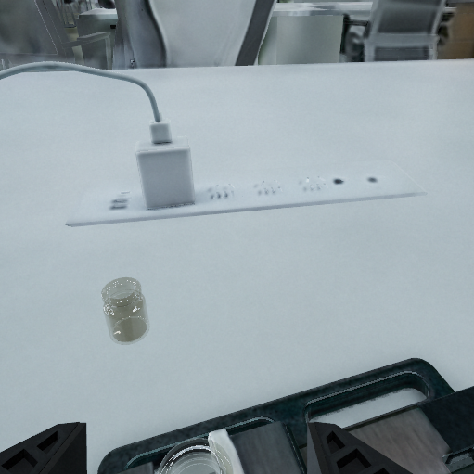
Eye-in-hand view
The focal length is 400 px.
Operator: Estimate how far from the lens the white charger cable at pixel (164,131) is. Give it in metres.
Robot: 0.300 metres.
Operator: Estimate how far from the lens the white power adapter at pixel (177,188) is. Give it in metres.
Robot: 0.317 metres.
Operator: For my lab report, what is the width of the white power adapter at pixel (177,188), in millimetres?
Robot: 41 millimetres.
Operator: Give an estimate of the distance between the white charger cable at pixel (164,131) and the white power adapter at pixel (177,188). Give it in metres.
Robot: 0.046 metres.
